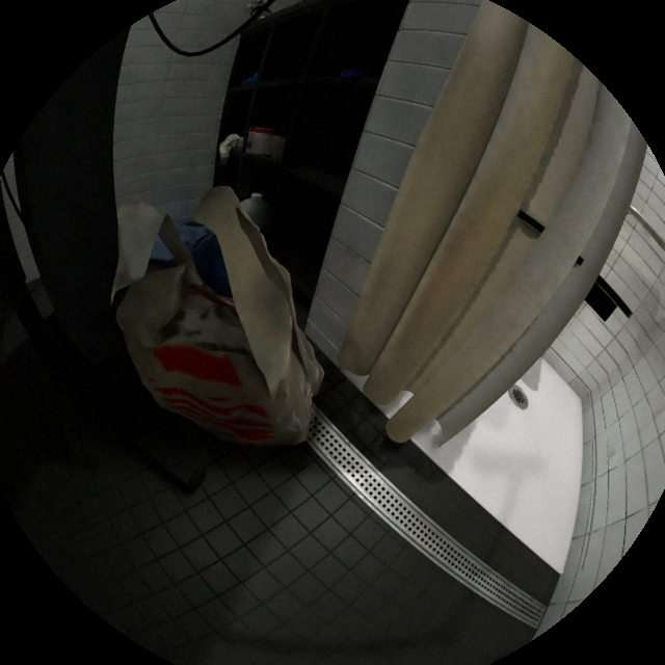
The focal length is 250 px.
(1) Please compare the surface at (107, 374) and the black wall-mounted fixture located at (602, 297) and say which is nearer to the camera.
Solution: The black wall-mounted fixture located at (602, 297).
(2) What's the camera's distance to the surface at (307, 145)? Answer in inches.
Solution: Approximately 21.6 in.
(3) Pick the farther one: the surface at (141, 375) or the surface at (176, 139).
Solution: The surface at (176, 139).
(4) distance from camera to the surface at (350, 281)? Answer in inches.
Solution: Approximately 19.4 in.
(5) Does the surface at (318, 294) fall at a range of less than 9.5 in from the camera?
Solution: No.
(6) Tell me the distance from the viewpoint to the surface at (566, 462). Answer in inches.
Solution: Approximately 21.4 in.
